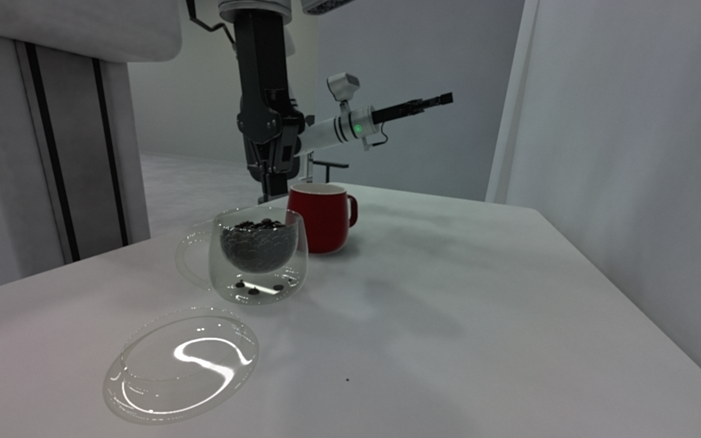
1. Need depth of the clear glass dish near (138, 390) from the camera. (Unit: cm) No need to be exact.
16 cm
2. How much distance lies between the clear glass dish near (138, 390) and the red cup near (332, 227), point to point, in cm? No need to be exact.
26 cm
3. Find the distance between the red cup near (332, 227) and the camera. (Unit: cm) No need to be exact.
39 cm
4. Quick one: depth of the spot at pixel (204, 25), in cm? No need to be exact.
22 cm
5. Taking 40 cm as the threshold, is the spot at pixel (333, 344) beyond it from the camera?
No
6. Please tell me the depth of the spot at pixel (603, 267) as seen from the camera. (Unit: cm) No need to be exact.
45 cm
